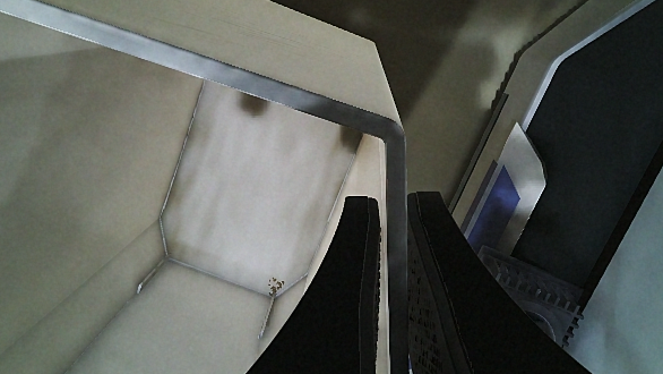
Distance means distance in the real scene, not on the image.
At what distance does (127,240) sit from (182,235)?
3.10 inches

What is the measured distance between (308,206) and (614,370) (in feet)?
1.004

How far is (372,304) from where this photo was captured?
9.4cm

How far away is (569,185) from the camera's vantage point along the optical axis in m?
0.408

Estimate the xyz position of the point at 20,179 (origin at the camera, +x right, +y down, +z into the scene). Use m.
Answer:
(-0.150, -0.004, 0.312)

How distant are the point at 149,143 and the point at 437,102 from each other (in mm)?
252

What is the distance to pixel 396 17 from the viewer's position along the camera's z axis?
552 millimetres

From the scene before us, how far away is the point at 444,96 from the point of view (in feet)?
1.857

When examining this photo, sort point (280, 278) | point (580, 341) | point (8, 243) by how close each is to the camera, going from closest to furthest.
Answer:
point (8, 243), point (580, 341), point (280, 278)

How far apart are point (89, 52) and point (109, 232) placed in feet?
0.588

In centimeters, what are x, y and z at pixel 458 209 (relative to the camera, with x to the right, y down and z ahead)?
(10.2, 1.8, 50.5)

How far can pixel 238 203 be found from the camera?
583 millimetres

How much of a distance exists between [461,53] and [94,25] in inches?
19.61

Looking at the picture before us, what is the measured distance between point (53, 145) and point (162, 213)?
26.7 cm

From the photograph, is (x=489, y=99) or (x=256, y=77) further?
(x=489, y=99)

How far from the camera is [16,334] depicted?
382mm

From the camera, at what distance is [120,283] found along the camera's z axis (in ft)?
1.692

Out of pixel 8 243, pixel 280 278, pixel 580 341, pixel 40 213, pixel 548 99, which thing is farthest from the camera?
pixel 280 278

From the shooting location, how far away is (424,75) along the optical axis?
1.846 feet

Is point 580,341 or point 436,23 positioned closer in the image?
point 580,341

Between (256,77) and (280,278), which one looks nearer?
(256,77)

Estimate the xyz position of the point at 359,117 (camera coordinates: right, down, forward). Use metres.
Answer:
(0.004, -0.010, 0.093)

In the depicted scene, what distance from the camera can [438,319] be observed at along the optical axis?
3.54 inches
